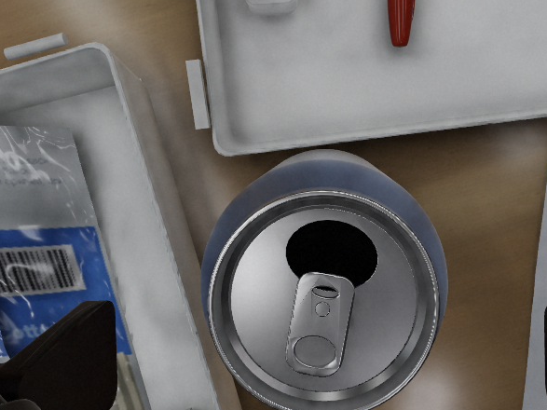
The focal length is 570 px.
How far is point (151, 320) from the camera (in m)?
0.252
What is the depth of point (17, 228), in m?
0.231
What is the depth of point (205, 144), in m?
0.251
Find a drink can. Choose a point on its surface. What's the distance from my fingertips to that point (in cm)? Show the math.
Where the fingertips would meet: at (330, 327), depth ≈ 13.3 cm
Drink can: at (340, 239), depth ≈ 13.5 cm
Ahead = object depth − fingertip depth = 13.5 − 13.3 = 0.2 cm
Right of the fingertips ≈ 0.2 cm
Down from the fingertips ≈ -2.0 cm
Total distance = √(ahead² + right² + down²) = √(0.2² + 0.2² + (-2.0)²) = 2.0 cm
